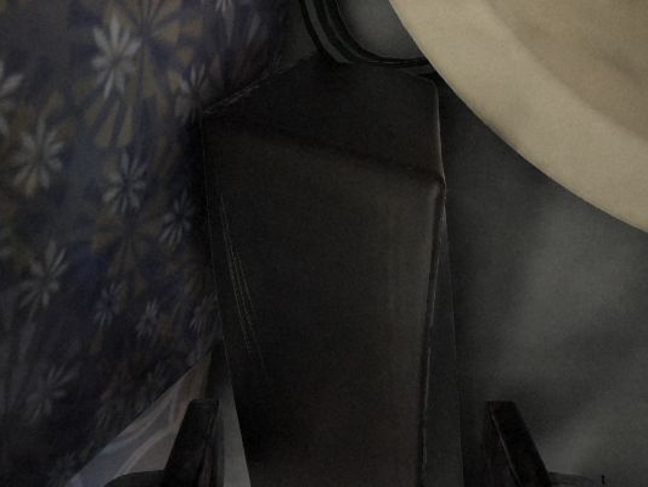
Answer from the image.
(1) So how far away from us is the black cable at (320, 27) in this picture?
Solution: About 0.168 metres from the camera.
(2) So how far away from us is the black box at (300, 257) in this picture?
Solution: About 0.142 metres from the camera.
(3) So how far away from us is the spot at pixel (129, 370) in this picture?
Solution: About 0.166 metres from the camera.
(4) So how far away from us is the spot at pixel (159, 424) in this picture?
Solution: About 0.210 metres from the camera.
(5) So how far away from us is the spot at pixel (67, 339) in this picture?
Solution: About 0.139 metres from the camera.
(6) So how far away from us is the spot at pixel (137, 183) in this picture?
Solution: About 0.143 metres from the camera.
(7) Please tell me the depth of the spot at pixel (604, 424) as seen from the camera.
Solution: 0.188 metres from the camera.
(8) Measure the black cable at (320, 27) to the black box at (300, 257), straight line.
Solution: It's about 0.055 metres.
